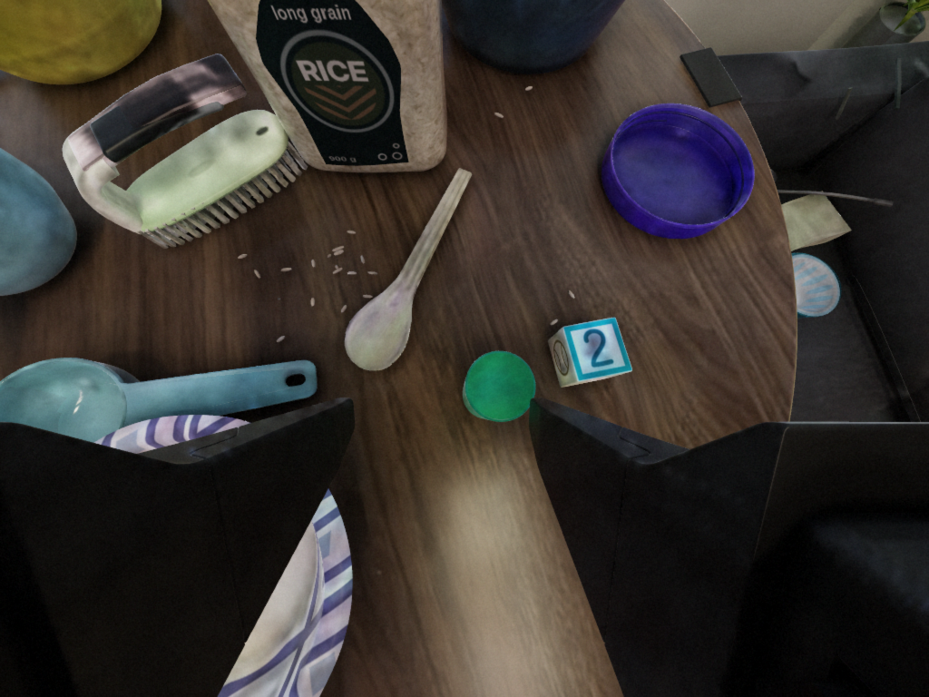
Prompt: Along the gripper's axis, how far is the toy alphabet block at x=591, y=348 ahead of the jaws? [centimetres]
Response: 6.5 cm

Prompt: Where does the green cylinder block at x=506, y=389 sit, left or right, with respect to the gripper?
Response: Right

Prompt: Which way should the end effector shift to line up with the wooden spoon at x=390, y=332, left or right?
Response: Left

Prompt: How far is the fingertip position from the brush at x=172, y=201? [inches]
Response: 8.4 in

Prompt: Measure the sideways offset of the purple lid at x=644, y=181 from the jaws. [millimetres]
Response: Right: 132 mm

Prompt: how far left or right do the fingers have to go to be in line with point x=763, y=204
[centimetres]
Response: Right: 21.4 cm

